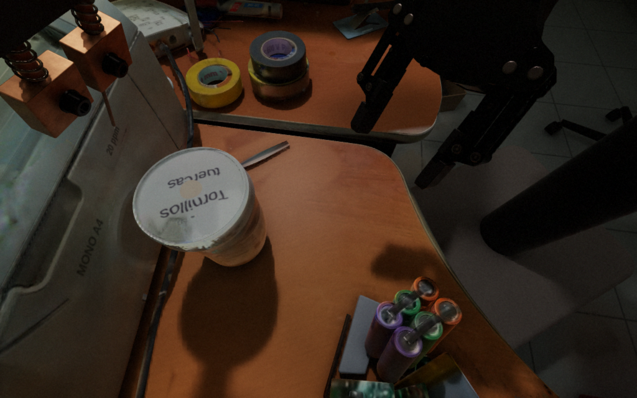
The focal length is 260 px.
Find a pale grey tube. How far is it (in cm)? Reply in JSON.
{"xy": [252, 10], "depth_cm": 40.1}
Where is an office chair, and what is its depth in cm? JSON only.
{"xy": [552, 129], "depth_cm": 120.1}
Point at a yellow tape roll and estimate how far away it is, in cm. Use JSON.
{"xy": [215, 68], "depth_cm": 33.6}
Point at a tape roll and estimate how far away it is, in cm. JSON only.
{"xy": [262, 88], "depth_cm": 32.3}
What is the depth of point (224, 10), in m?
0.407
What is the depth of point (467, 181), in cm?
82.3
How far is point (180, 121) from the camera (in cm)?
28.5
